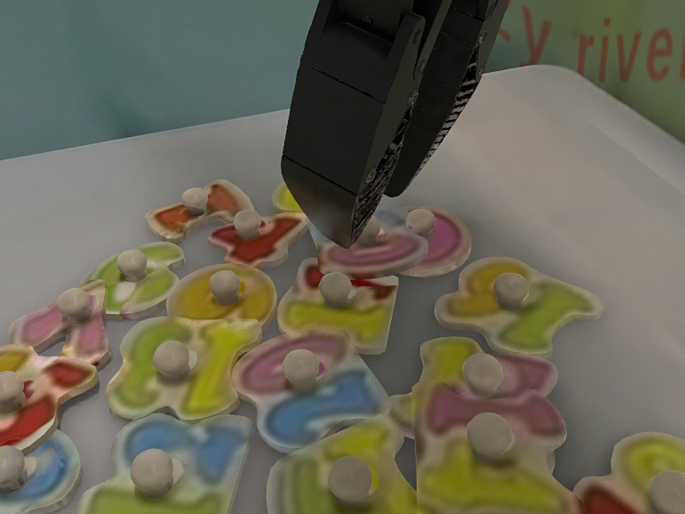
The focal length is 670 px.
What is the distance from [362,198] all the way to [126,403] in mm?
98

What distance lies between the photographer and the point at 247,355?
223 millimetres

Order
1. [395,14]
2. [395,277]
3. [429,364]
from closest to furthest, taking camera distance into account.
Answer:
[395,14] → [429,364] → [395,277]

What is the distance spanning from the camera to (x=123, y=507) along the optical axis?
180 millimetres

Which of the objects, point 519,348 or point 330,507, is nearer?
point 330,507

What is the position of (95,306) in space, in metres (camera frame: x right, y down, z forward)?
(-0.091, 0.018, 0.243)

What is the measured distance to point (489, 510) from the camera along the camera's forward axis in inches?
6.69

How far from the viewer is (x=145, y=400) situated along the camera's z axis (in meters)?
0.209

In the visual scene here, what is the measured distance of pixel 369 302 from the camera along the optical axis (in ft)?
0.788

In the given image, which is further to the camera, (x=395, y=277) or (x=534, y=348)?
(x=395, y=277)

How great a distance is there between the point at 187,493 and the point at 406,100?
123 mm

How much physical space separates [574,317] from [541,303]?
0.011m

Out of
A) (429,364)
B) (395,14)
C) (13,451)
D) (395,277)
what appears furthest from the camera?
(395,277)

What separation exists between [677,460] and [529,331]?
0.188ft

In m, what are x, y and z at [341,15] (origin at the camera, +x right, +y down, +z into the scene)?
(0.000, -0.064, 0.177)

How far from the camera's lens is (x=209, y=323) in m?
0.232

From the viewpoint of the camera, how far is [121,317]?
245mm

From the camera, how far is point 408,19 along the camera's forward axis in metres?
0.163

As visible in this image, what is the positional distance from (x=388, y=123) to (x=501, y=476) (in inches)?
3.83

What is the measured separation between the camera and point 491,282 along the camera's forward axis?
0.246 m

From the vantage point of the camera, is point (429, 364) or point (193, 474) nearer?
point (193, 474)

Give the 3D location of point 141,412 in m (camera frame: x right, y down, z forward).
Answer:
(-0.062, 0.048, 0.205)

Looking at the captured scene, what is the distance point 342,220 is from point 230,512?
0.089m
